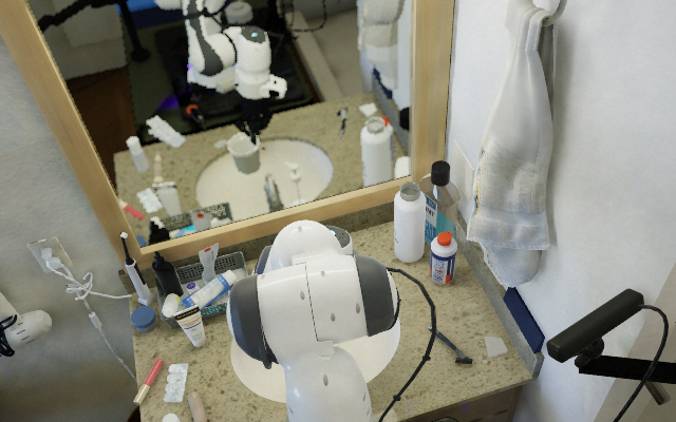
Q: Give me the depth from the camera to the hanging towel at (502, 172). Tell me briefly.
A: Maybe 1.22 metres.
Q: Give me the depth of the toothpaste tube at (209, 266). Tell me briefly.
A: Maybe 1.68 metres.
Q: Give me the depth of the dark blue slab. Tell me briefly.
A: Maybe 1.45 metres.
